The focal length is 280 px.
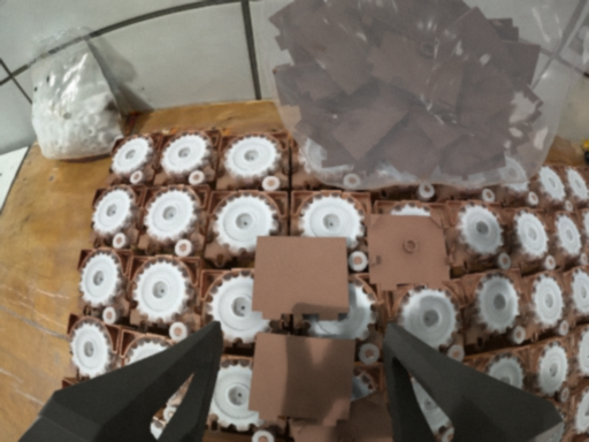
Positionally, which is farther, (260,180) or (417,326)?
(260,180)

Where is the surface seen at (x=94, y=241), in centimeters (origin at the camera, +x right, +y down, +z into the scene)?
(-17.2, 1.7, 19.4)

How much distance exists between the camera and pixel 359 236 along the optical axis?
185mm

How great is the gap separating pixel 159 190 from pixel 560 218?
0.37 metres

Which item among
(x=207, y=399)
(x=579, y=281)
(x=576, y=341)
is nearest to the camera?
(x=207, y=399)

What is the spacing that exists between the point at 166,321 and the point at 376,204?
0.542 ft

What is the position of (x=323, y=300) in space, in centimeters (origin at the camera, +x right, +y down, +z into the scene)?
(1.7, 4.7, 15.5)

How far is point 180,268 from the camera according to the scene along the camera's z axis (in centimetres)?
17.8

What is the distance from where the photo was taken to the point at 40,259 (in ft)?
0.69

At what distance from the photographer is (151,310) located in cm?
16.2

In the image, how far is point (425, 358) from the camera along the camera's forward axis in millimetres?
68

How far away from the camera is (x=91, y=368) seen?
5.58 inches

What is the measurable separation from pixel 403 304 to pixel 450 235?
69 mm

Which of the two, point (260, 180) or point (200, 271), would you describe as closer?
point (200, 271)

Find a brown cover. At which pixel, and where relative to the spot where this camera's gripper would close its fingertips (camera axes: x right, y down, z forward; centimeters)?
[298,281], offset (-0.1, -1.2, 5.3)

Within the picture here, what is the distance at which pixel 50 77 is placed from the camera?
0.19 meters

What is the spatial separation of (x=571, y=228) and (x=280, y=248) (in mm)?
283

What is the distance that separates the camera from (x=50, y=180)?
0.838 ft
